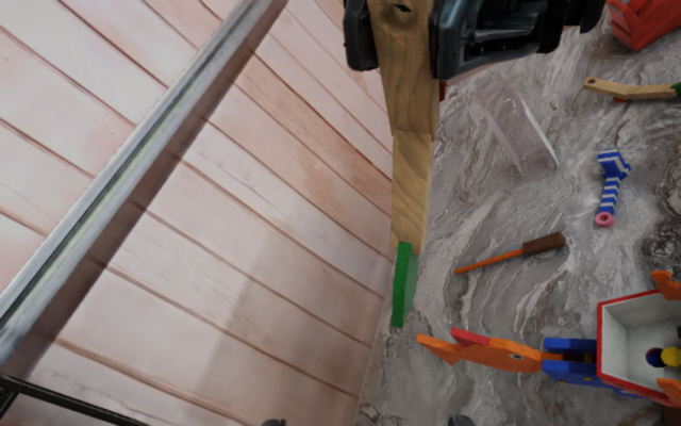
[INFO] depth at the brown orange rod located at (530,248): 45.1 cm
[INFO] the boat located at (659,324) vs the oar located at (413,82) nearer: the oar
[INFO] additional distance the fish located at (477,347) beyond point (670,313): 7.6 cm
